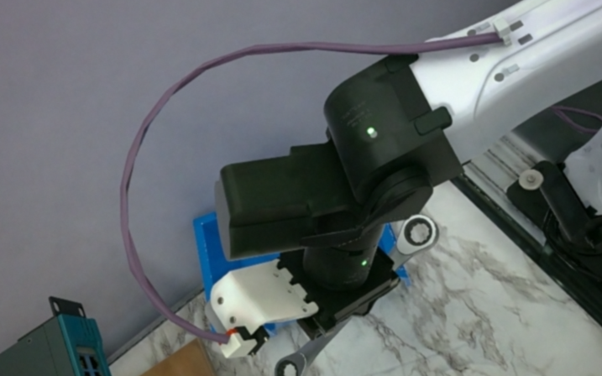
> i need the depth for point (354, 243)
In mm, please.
378
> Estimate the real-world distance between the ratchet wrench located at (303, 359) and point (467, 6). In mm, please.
525
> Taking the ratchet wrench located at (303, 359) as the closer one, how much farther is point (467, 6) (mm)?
193
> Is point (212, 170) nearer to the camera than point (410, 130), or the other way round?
point (410, 130)
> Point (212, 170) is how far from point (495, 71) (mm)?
428
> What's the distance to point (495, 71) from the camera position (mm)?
278
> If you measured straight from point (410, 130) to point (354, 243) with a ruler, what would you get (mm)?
118
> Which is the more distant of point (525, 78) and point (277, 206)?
point (277, 206)
